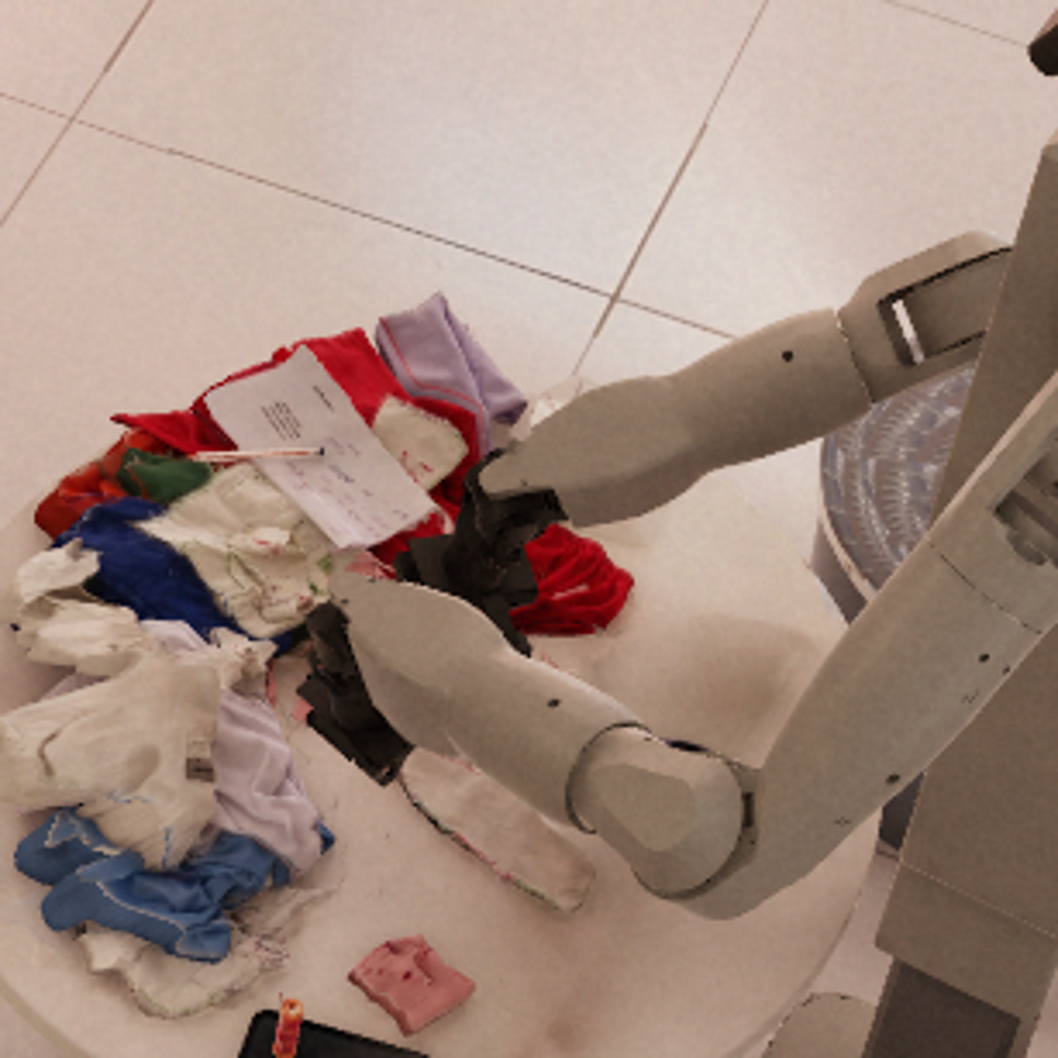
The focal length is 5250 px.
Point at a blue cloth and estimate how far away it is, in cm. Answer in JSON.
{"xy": [143, 908], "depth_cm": 436.8}
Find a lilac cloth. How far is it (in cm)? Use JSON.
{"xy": [435, 356], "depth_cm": 482.0}
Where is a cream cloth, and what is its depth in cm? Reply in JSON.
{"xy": [149, 773], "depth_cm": 438.2}
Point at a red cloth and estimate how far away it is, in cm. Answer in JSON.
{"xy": [346, 370], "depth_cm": 479.5}
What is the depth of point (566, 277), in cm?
601.7
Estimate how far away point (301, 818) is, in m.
4.468
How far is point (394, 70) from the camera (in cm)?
621.0
